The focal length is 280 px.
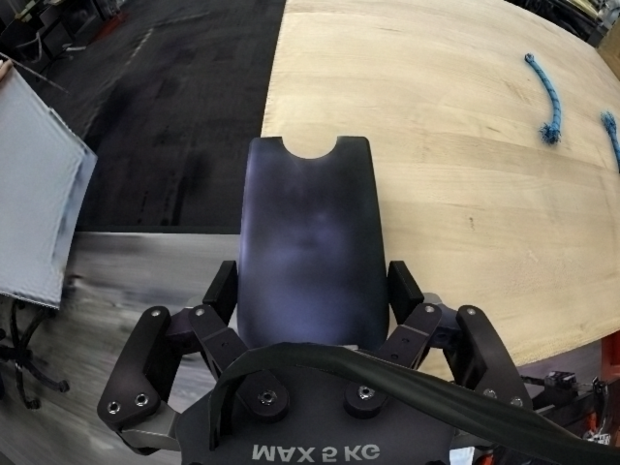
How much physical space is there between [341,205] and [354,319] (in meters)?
0.065

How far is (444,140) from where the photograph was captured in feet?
0.836

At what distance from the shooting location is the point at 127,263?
1.086 meters

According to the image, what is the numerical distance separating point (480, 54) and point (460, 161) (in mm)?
249

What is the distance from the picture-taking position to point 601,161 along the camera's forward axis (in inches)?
10.21

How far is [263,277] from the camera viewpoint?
0.486 feet

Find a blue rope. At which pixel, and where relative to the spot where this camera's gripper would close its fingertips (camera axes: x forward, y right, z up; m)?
(551, 137), offset (0.092, 0.317, 0.145)

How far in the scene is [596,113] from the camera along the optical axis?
0.989 ft

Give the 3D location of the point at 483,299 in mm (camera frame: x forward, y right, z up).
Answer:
(200, 146, -56)

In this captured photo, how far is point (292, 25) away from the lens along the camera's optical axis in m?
0.331

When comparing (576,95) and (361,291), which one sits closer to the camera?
(361,291)

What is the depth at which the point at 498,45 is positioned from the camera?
1.119 ft

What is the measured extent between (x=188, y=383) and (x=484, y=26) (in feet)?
4.575

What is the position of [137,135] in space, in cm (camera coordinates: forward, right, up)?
(134.3, -99.8, 56.2)

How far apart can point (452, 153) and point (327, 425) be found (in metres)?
0.266

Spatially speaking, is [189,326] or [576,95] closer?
[189,326]

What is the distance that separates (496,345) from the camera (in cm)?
8.4

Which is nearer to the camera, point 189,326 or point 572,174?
point 189,326
